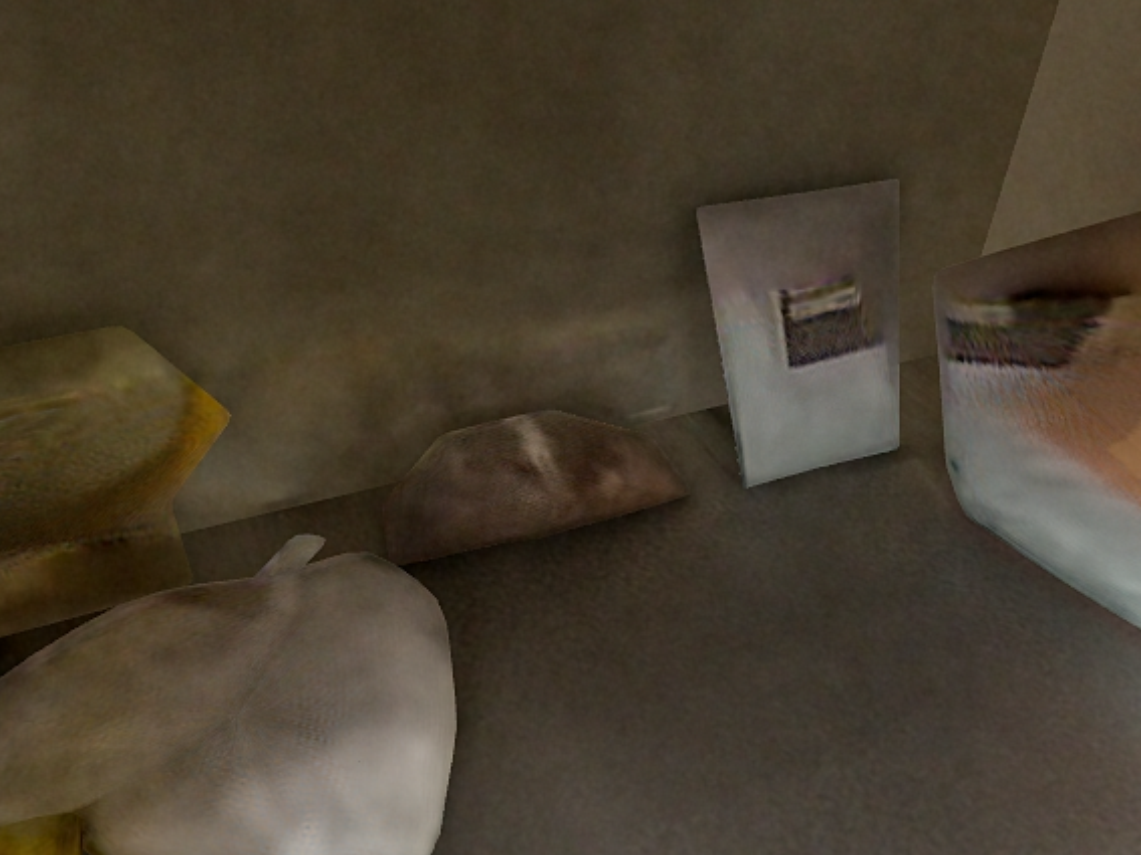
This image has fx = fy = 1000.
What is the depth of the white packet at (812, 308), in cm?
51.8
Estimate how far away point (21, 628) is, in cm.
39.6
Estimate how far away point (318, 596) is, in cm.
34.5
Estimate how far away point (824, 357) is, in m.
0.517
